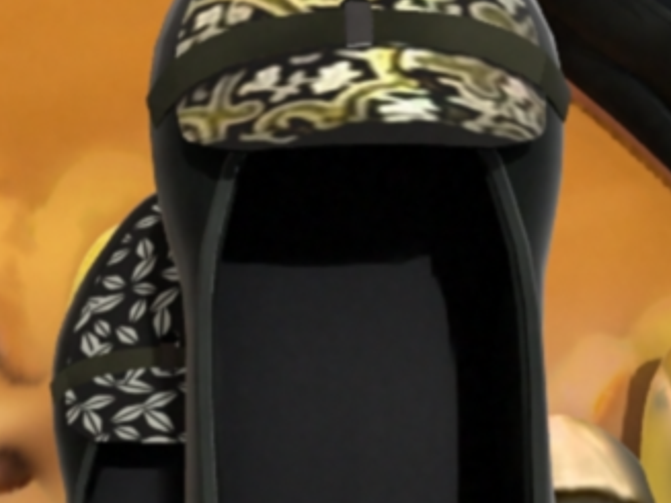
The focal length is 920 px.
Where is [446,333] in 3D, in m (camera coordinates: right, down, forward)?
(0.023, 0.017, 0.197)

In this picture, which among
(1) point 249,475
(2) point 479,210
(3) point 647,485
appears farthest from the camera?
(3) point 647,485

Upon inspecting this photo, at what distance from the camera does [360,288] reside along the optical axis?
20.1 cm

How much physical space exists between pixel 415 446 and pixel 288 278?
0.144ft

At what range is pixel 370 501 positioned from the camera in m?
0.183

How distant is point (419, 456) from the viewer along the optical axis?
187mm

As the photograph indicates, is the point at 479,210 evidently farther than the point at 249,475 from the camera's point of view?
Yes

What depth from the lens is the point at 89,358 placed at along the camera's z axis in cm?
29.3

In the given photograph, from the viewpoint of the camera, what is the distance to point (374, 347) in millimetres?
196

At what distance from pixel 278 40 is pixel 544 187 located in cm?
5.6

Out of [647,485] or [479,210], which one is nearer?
[479,210]

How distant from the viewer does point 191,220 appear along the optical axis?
0.551 ft

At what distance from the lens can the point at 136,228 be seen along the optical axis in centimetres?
33.7

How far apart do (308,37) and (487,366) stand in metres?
0.077

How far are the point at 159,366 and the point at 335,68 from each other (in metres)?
0.156

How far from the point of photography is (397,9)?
6.73 inches

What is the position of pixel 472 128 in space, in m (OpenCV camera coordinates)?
(0.023, -0.021, 0.155)

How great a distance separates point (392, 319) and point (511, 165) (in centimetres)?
4.7

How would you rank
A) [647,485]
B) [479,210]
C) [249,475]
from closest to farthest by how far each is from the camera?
[249,475] → [479,210] → [647,485]

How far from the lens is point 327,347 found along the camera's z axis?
19.6cm

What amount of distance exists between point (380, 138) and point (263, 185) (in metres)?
0.066

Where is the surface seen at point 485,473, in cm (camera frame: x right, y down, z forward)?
(2.9, 4.3, 18.6)
